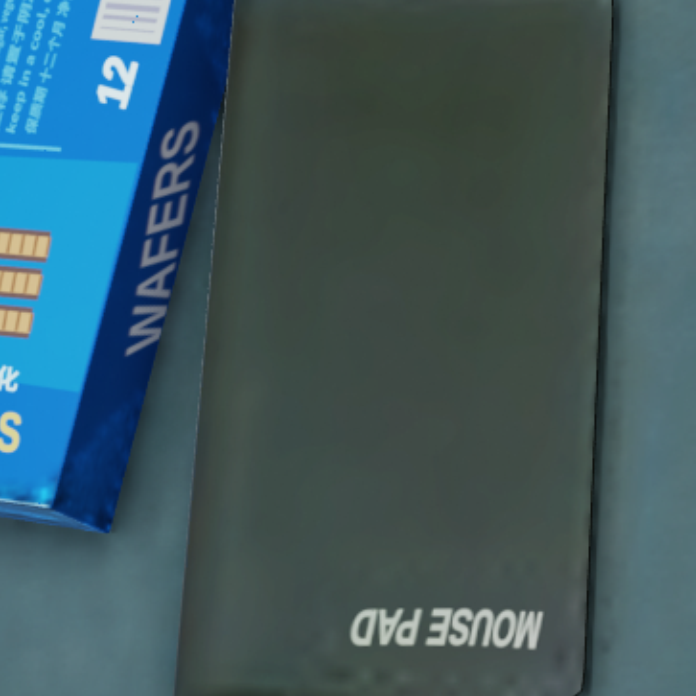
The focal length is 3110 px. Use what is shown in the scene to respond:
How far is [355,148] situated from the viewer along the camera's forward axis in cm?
104.6

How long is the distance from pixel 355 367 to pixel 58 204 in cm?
12.2

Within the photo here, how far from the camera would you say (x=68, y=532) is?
1.07m

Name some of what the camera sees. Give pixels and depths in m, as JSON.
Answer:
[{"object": "blue cookie box", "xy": [60, 240], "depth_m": 1.059}]

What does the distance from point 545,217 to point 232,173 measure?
11.1 centimetres

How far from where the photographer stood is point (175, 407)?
1.07m

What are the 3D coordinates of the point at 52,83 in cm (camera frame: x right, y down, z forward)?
(-10.3, -9.2, 107.8)

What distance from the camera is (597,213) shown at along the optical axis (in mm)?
1014

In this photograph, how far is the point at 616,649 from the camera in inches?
38.48

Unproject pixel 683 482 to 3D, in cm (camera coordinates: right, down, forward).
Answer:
(10.5, 4.2, 98.2)

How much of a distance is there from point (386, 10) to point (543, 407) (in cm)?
15.2

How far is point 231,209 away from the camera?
1054 mm

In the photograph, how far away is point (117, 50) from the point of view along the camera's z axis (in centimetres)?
107.0

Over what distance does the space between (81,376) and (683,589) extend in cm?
21.5

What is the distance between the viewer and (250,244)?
41.23 inches
